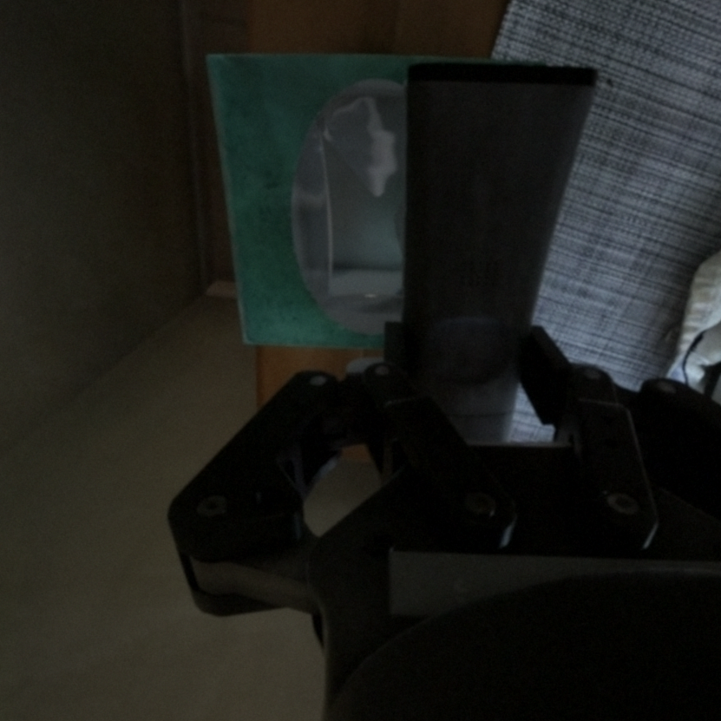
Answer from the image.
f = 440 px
1. At what distance from the camera does the dark gray remote control located at (453, 311) appear?
A: 23 cm
B: 9 cm
C: 15 cm
D: 37 cm
C
2. At what distance from the camera does the spot at (404, 628) appear?
A: 4 cm
B: 2 cm
C: 6 cm
C
3. At what distance from the camera does the spot at (363, 429) appear?
A: 20 cm
B: 13 cm
C: 8 cm
B
4. At what distance from the camera does the spot at (121, 268) appear?
A: 108 cm
B: 64 cm
B
5. At what distance from the camera does the spot at (280, 652) appear?
A: 134 cm
B: 83 cm
C: 51 cm
D: 32 cm
D
6. At what distance from the camera does the spot at (630, 38) appear?
A: 47 cm
B: 24 cm
B
